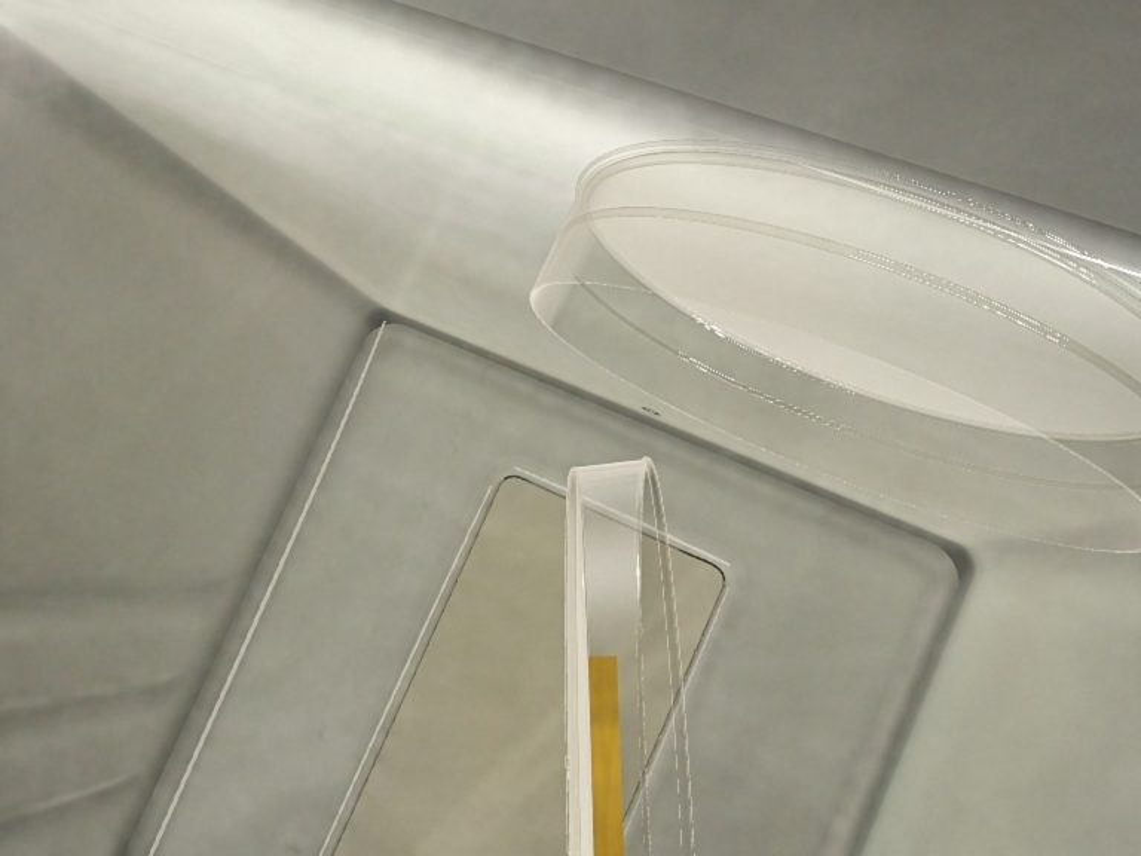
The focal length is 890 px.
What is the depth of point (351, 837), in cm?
35.8
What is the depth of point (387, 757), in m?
0.361
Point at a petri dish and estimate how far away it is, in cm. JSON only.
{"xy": [621, 679], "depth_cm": 8.8}
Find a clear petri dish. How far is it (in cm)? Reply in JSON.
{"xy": [911, 404], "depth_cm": 16.3}
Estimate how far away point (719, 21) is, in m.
0.102
